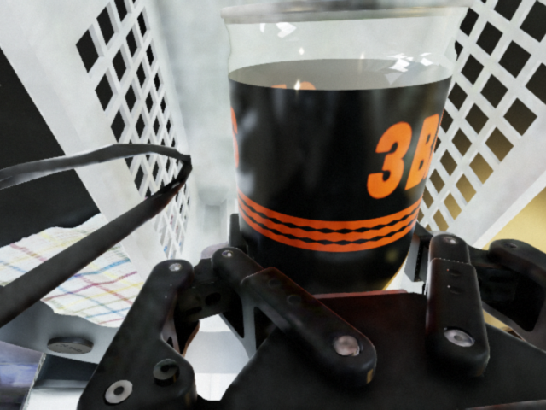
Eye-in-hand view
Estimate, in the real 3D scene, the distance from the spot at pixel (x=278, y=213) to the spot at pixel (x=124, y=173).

7cm

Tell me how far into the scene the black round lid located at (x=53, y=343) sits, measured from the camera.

57cm

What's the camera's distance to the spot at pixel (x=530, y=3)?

13cm

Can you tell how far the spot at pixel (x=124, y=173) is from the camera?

13cm

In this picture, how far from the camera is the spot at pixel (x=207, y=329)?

25cm

